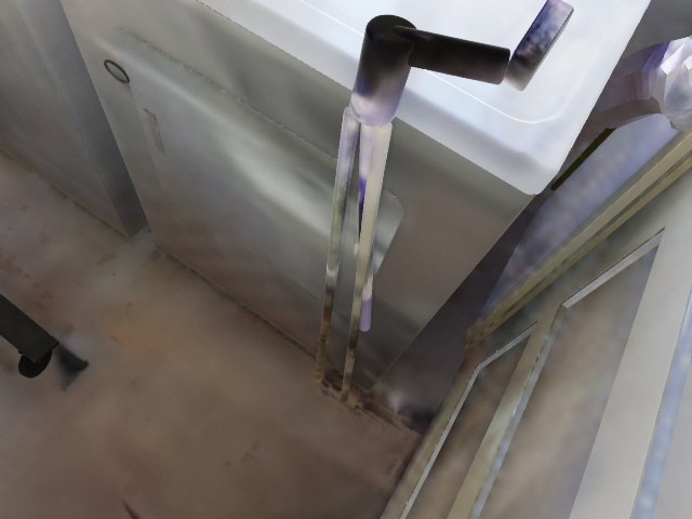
camera-to-pixel (x=138, y=427) distance (inches): 43.9
pixel (x=424, y=82) depth (from camera) (inches): 18.5
pixel (x=558, y=330)/pixel (x=215, y=397) closer to camera: pixel (x=558, y=330)
estimated depth of pixel (x=146, y=461) (inches): 42.6
pixel (x=157, y=372) camera depth (inches): 46.5
